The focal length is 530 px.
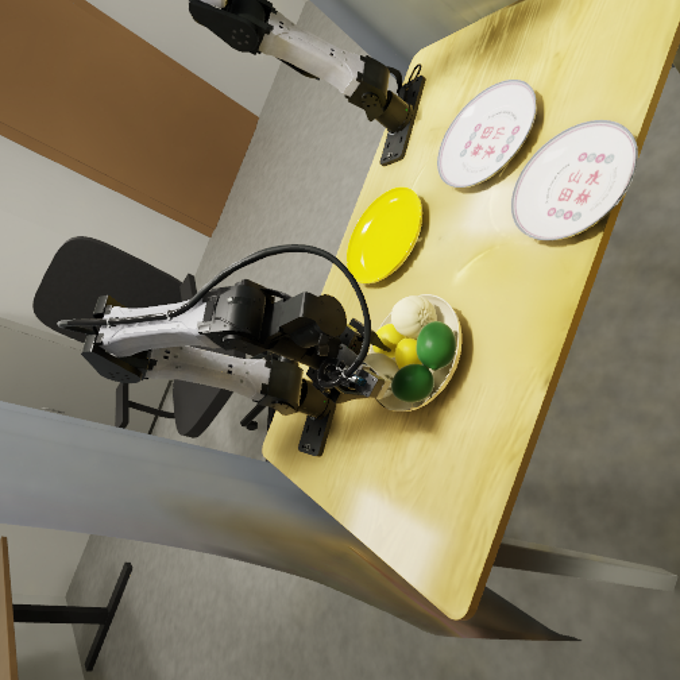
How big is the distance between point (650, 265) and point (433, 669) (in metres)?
1.249

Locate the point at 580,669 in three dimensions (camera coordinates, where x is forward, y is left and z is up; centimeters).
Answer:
(119.9, -54.6, -74.8)

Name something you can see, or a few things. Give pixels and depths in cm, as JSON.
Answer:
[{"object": "green fruit", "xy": [418, 382], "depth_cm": 77.1}, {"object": "white fruit", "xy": [405, 313], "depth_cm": 81.3}, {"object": "yellow plate", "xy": [383, 242], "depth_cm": 104.1}, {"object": "white printed plate", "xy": [579, 167], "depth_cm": 74.0}]

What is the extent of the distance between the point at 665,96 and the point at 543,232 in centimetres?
115.1

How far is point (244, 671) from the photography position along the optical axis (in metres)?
2.100

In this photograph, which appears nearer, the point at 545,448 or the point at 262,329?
the point at 262,329

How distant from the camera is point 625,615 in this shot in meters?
1.168

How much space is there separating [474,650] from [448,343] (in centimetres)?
105.9

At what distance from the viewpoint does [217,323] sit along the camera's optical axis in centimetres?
68.0

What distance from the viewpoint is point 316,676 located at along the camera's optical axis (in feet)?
5.913

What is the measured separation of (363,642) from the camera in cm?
169.6

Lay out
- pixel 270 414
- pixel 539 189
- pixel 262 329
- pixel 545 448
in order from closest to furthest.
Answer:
pixel 262 329, pixel 539 189, pixel 545 448, pixel 270 414

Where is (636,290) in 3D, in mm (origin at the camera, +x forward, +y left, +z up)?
(1394, -779, 130)

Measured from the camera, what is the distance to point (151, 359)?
828 millimetres

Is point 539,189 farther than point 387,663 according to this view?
No

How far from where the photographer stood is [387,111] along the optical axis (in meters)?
1.079

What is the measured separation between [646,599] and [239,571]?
5.603 ft

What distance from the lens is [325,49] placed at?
3.239ft
